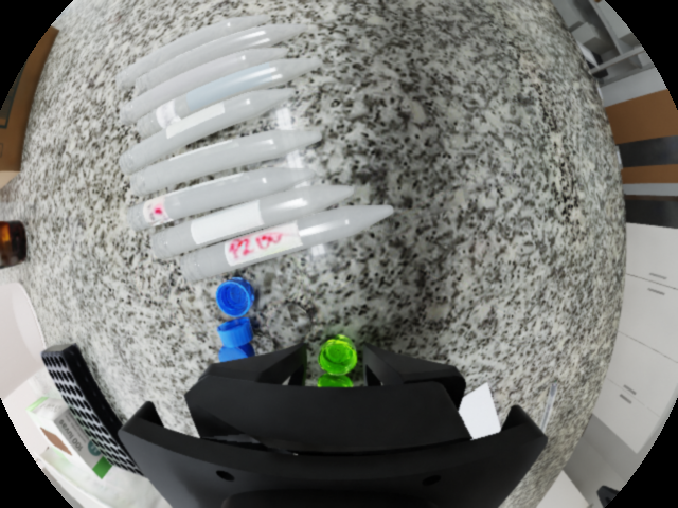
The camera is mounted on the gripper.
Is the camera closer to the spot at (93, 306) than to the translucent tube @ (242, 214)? no
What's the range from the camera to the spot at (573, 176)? 129 millimeters
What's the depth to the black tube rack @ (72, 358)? 137 millimeters
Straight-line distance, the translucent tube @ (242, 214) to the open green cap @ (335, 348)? 92 millimeters
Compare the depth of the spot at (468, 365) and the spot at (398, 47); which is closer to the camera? the spot at (398, 47)
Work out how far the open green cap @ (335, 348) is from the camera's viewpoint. 144 millimeters
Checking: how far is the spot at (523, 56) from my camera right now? 114 millimeters
